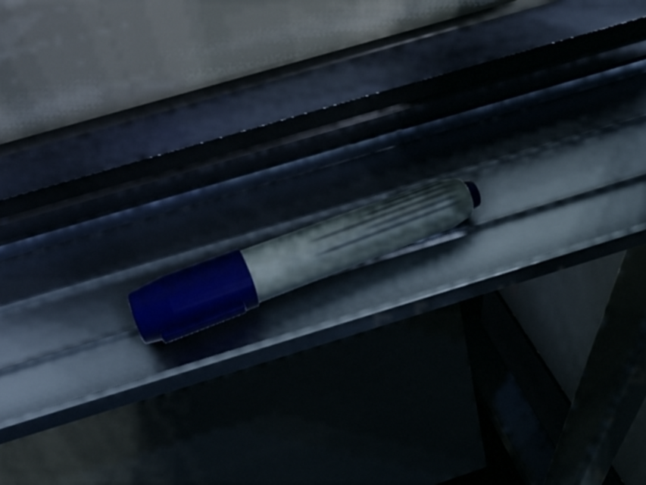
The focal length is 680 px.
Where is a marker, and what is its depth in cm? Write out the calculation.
Location: (207, 296)
Endpoints: (134, 320), (478, 189)
Span in pixels = √((478 - 134)² + (320 - 189)²) = 368 px
Actual span ≈ 12.2 cm
Distance = focal length × actual span / span in pixels = 680 × 12.2 / 368 = 22.5 cm
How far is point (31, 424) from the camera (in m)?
0.206
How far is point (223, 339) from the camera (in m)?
0.225
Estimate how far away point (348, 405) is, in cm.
78.1
